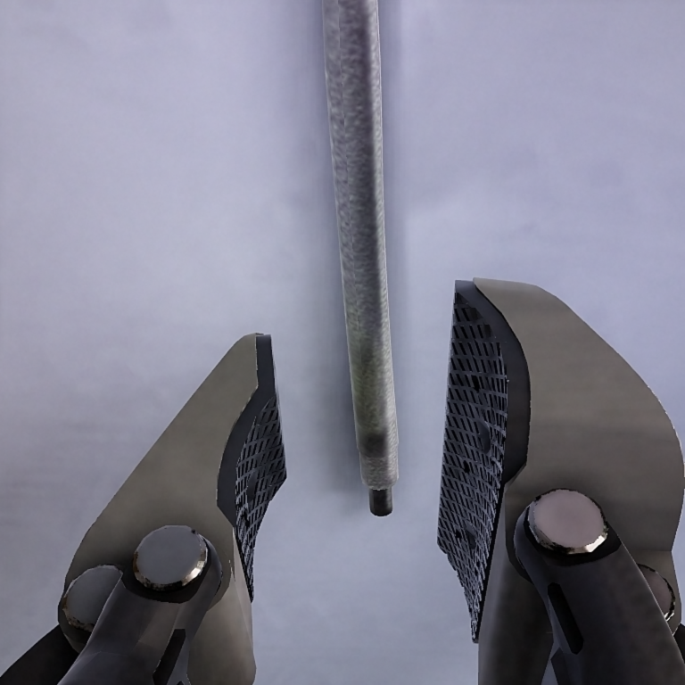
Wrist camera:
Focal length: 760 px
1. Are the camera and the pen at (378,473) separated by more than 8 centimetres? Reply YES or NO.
YES.
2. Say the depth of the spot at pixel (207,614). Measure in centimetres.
It's roughly 8.4 centimetres from the lens.
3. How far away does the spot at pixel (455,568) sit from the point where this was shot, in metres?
About 0.134 metres.
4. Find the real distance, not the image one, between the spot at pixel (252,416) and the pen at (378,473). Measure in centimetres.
My estimate is 7.8 centimetres.
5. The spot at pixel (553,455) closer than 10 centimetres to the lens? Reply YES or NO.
YES.
